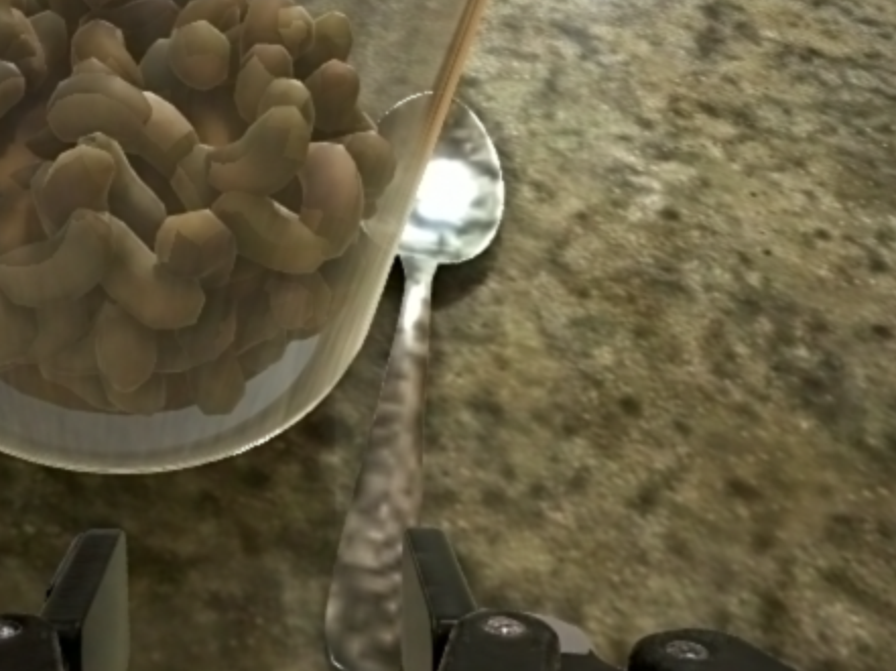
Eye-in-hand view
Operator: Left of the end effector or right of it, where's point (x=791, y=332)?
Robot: right
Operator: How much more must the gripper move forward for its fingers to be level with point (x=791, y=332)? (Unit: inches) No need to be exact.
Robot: 5 inches
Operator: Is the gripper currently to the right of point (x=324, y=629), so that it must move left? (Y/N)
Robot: N
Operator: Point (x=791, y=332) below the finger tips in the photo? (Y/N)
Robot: N
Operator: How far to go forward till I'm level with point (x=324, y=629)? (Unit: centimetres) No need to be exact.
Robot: 4 centimetres
